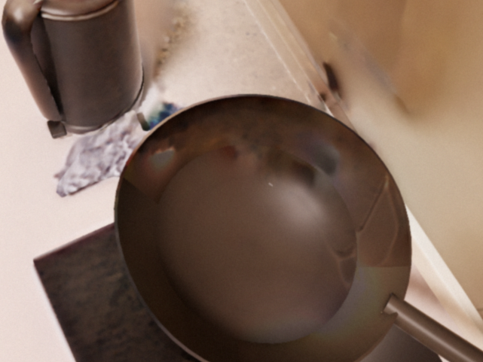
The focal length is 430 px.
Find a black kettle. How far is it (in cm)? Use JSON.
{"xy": [56, 13], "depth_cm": 41.6}
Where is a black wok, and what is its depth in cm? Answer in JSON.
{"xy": [204, 187], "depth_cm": 53.5}
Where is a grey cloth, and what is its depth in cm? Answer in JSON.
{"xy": [112, 141], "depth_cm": 59.5}
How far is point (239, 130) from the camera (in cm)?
51.9
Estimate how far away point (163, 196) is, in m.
0.50
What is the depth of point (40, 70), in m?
0.46
